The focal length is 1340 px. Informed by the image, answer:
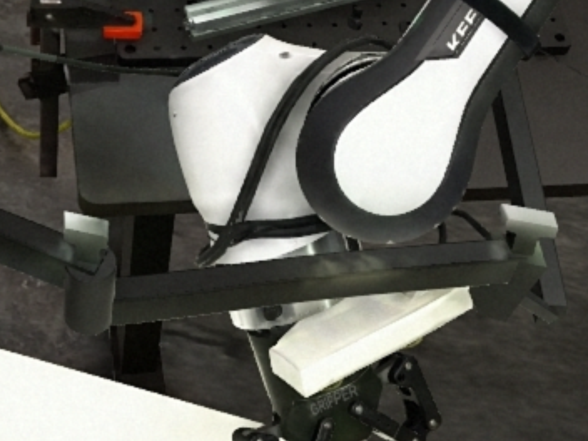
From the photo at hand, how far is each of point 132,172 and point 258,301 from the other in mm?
496

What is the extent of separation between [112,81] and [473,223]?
0.45 meters

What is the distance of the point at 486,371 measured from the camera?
2.10 m

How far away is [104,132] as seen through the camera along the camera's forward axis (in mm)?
1215

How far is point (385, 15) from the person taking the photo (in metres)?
1.34

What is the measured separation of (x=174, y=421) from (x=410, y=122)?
16.03 inches

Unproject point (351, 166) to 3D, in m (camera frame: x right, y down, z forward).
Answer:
(0.032, -0.030, 0.753)

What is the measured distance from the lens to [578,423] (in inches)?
81.39

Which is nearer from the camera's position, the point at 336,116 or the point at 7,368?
the point at 336,116

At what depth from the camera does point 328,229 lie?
86.5 centimetres

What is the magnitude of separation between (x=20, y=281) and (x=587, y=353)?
90.3 centimetres

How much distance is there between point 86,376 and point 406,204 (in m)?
0.41

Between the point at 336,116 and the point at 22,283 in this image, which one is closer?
the point at 336,116

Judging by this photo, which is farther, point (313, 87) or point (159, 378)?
point (159, 378)

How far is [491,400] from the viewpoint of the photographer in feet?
6.79

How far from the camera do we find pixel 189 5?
127.5cm

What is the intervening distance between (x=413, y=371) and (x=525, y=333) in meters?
1.25

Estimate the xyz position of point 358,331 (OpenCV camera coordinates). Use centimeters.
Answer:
(3.9, 6.8, 81.9)

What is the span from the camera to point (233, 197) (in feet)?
2.78

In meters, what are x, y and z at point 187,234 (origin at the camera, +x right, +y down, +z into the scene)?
(-0.172, 0.023, 2.180)

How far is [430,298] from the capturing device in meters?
0.84

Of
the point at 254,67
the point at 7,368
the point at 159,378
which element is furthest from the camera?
the point at 159,378

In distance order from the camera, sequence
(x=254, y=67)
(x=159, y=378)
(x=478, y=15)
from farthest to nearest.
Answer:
(x=159, y=378) > (x=254, y=67) > (x=478, y=15)
